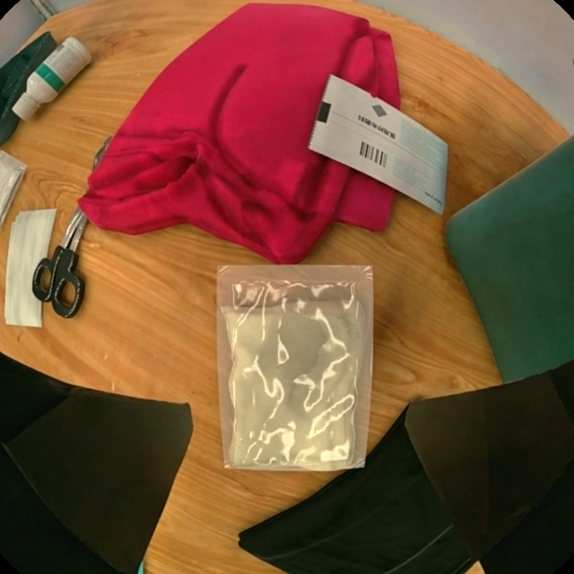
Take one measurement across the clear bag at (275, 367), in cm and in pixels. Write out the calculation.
Physical size ≈ 8.3 cm
Edge pixels: (217, 367), (372, 367)
Apparent size = 372 - 217 = 155 px
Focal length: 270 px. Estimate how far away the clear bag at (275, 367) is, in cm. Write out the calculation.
Distance = focal length × physical size / apparent size = 270 × 8.3 / 155 = 14.5 cm
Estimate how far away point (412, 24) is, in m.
0.171
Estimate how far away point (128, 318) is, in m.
0.151
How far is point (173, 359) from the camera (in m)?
0.149
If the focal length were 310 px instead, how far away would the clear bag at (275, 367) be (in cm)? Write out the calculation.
Distance = focal length × physical size / apparent size = 310 × 8.3 / 155 = 16.6 cm
